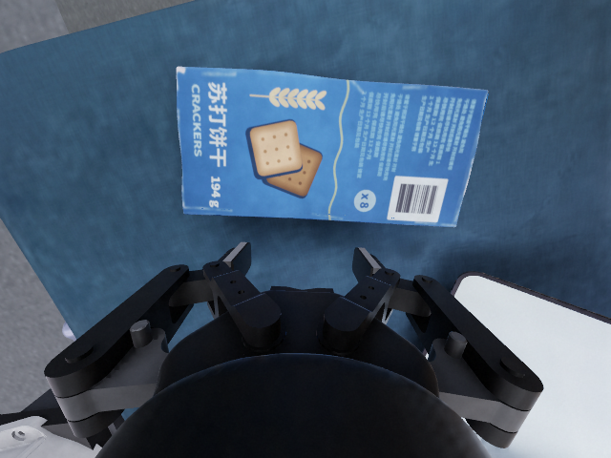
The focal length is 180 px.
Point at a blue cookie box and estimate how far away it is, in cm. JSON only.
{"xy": [386, 176], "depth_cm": 13.2}
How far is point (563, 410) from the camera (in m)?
0.133
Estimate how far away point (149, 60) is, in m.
0.154
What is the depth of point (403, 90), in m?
0.121
